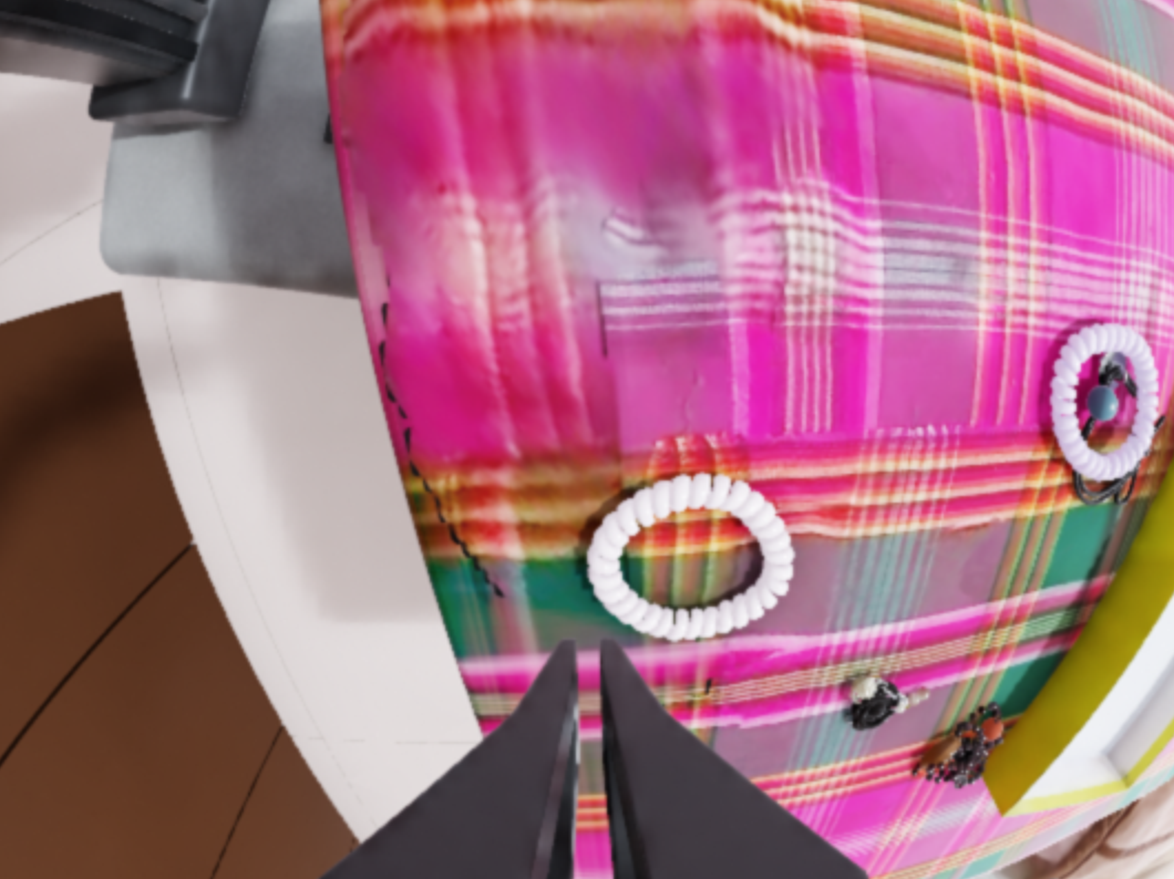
Query: How far away from the viewer does the dark beaded accessory near 969,758 sit?
Result: 0.197 metres
Query: Width across the white spiral hair tie near 763,519, please.
Result: 0.057 metres
Query: What's the distance from my viewpoint to the white spiral hair tie near 763,519?
Result: 0.147 metres
